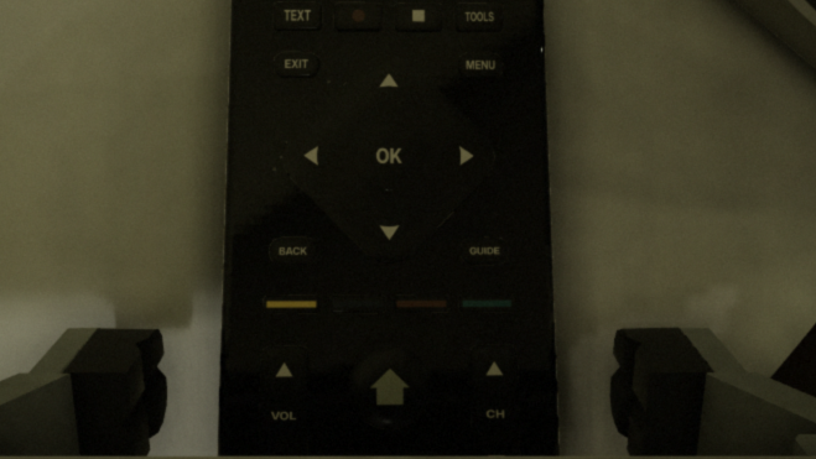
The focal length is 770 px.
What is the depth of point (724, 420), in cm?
11.0
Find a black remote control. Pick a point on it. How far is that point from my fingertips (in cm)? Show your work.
Where the fingertips would meet: pixel (388, 361), depth: about 13.3 cm
Black remote control: pixel (419, 295), depth: about 12.6 cm
Forward = object depth - fingertip depth = 12.6 - 13.3 = -0.7 cm
Right of the fingertips: about 0.5 cm
Down from the fingertips: about -1.3 cm
Distance = sqrt(forward^2 + right^2 + down^2) = sqrt((-0.7)^2 + 0.5^2 + (-1.3)^2) = 1.6 cm
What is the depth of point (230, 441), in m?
0.122
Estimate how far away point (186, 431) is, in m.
0.147
